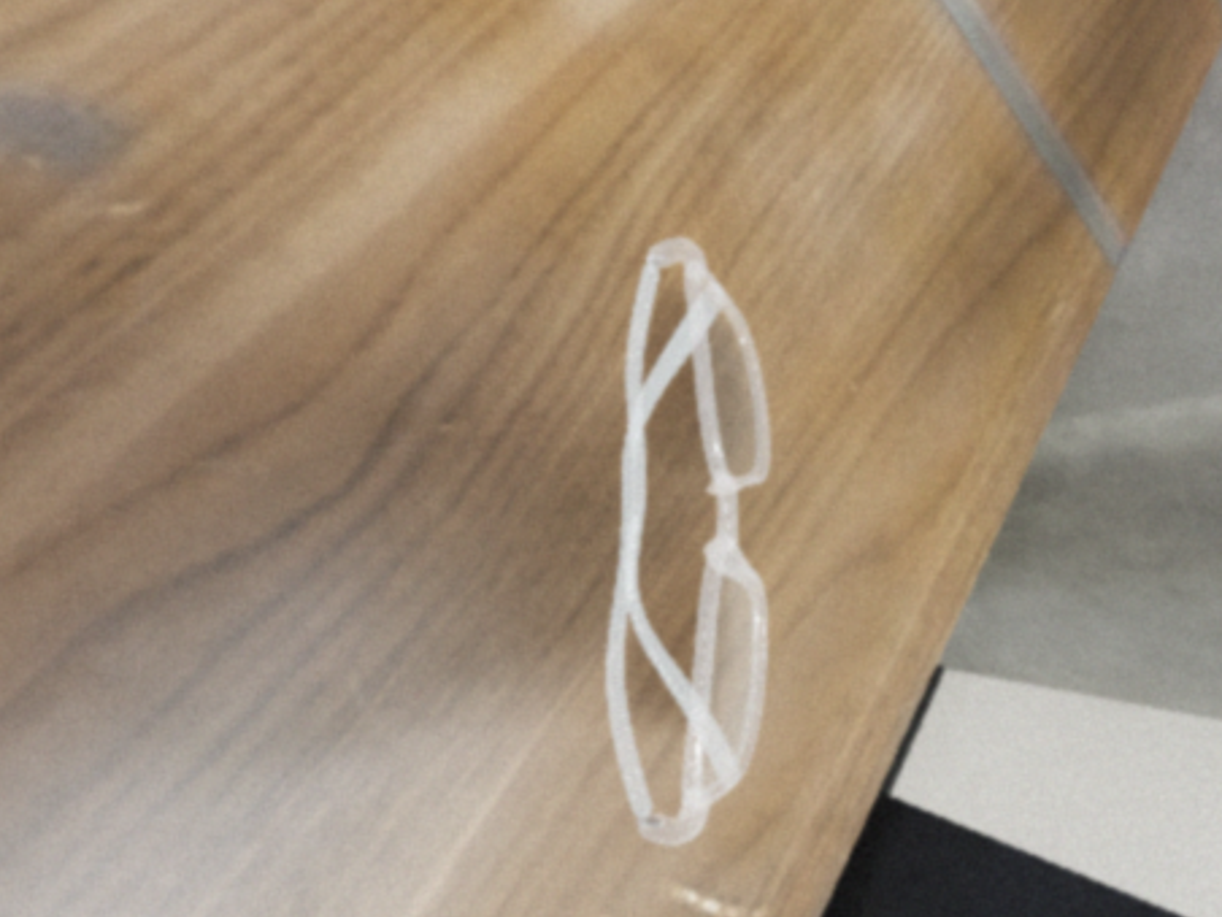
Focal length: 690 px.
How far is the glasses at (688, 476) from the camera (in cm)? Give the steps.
Real span ≈ 13.2 cm
Opposite edges: (684, 840), (692, 243)
Span in the image = √((692 − 684)² + (840 − 243)²) = 597 px
Distance = focal length × real span ÷ span in the image = 690 × 13.2 ÷ 597 = 15.3 cm
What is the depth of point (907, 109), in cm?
25.2
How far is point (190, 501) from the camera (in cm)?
13.7
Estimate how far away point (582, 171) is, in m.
0.185
